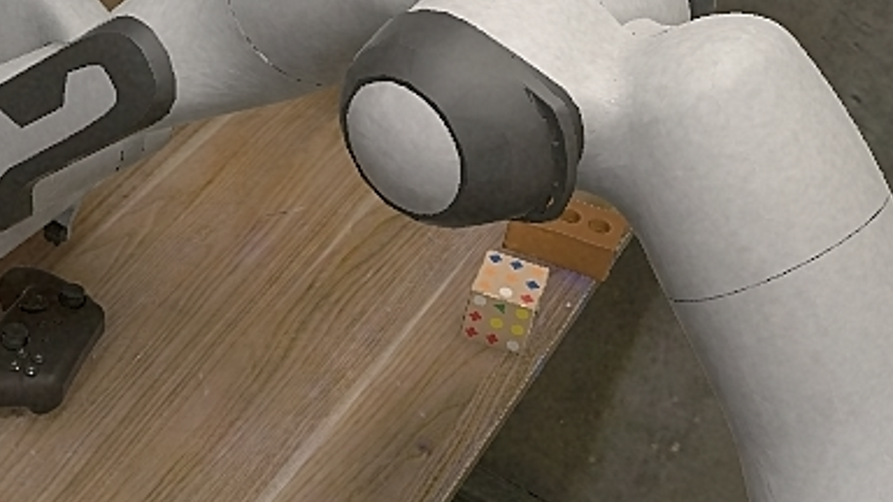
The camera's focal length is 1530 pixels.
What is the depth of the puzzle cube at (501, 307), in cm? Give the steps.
Actual span ≈ 8.0 cm
Edge pixels: (489, 346), (518, 258)
Span in pixels = √((518 - 489)² + (346 - 258)²) = 93 px
Distance = focal length × actual span / span in pixels = 1530 × 8.0 / 93 = 131.6 cm
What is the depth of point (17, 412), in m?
1.200
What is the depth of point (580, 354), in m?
2.145
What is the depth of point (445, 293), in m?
1.356
